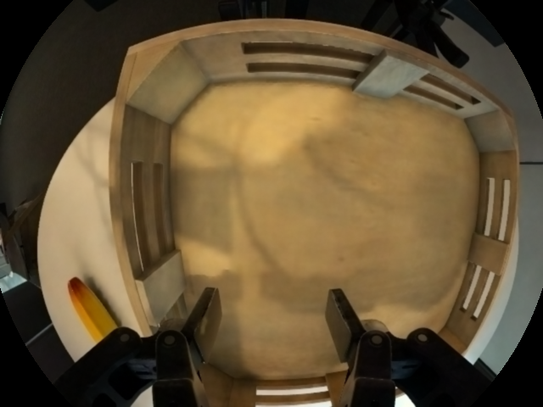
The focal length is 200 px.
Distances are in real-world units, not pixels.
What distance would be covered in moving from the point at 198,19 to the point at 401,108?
1.327 meters

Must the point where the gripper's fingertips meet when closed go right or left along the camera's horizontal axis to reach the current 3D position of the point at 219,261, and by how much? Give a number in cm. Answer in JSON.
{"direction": "left", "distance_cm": 3.6}

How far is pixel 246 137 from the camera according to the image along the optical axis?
116mm

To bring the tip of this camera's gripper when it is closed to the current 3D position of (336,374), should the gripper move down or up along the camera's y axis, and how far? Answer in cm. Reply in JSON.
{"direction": "down", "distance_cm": 12.1}

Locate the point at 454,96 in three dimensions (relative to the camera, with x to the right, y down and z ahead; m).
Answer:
(0.134, -0.078, 0.082)

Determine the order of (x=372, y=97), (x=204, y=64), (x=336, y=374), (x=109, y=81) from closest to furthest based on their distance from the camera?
(x=204, y=64), (x=372, y=97), (x=336, y=374), (x=109, y=81)

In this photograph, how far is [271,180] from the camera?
0.391 ft

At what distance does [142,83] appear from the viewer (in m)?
0.065

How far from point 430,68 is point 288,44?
8.2 centimetres

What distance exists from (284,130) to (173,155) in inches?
2.95

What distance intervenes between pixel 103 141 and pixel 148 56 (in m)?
0.103

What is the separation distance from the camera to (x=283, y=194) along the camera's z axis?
120 millimetres

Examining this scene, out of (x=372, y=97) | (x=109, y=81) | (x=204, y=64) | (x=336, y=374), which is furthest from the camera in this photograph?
(x=109, y=81)

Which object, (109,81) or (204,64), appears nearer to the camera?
(204,64)

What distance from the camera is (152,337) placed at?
0.181 feet

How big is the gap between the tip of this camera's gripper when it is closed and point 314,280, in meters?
0.038

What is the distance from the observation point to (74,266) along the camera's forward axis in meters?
0.134

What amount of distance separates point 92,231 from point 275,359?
20.7 centimetres

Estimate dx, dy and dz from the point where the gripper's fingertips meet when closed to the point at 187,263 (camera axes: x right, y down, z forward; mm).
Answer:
(-60, -12, 24)

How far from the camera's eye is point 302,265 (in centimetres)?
12.6

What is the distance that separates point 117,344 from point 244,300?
0.097m

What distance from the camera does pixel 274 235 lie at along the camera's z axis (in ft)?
0.405

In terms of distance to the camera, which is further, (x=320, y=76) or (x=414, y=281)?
(x=414, y=281)

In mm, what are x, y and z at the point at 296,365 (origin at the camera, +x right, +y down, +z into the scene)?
(24, 153, 139)

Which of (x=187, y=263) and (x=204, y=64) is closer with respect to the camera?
(x=204, y=64)

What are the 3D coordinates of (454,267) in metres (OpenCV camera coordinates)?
(0.185, 0.065, 0.129)

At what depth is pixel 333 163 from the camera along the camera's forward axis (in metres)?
0.118
